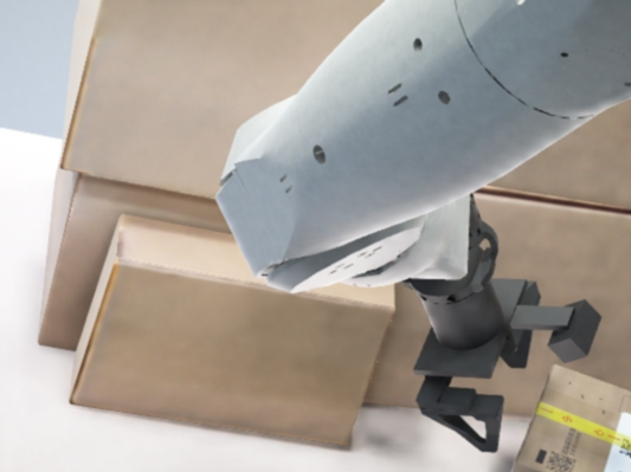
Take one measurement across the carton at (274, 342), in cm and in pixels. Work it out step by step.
True span ≈ 24.1 cm
Endpoints: (90, 308), (376, 361)
Span in the image = √((376 - 90)² + (361 - 308)²) = 291 px
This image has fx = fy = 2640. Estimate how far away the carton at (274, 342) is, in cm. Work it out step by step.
Distance from the camera = focal length × true span / span in the image = 2640 × 24.1 / 291 = 218.6 cm
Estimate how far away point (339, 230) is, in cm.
148.1
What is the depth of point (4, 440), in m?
2.12
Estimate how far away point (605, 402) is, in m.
2.20
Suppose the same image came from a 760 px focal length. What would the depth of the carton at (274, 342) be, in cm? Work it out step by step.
Distance from the camera = focal length × true span / span in the image = 760 × 24.1 / 291 = 62.9 cm
